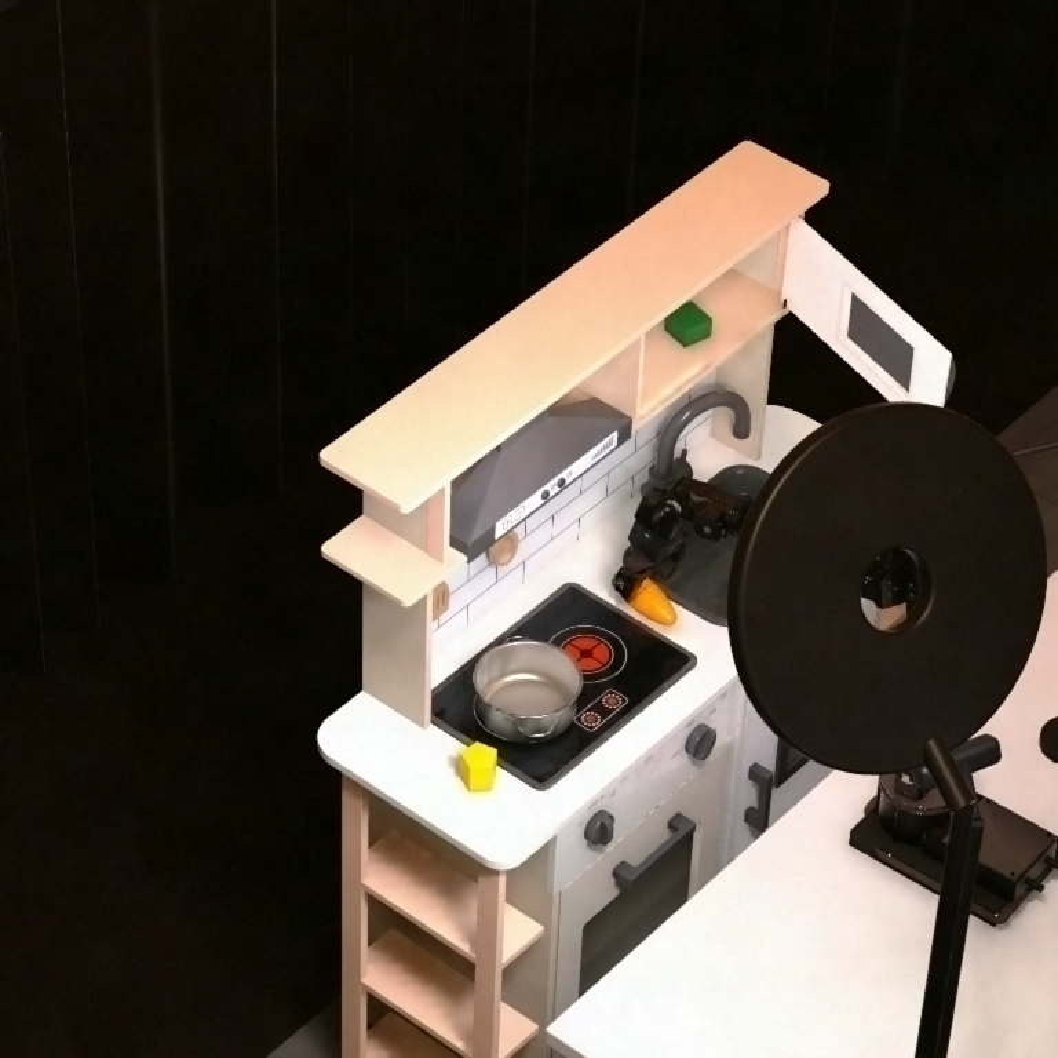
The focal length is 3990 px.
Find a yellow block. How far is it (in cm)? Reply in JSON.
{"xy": [485, 776], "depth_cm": 428.8}
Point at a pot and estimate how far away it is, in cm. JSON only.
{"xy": [507, 695], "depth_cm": 440.6}
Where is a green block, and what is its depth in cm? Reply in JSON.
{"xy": [689, 332], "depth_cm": 443.7}
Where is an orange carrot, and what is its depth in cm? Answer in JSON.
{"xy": [661, 609], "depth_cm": 448.3}
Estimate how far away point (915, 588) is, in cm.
420.6
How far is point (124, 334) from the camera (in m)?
5.02
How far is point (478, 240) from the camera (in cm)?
560.9
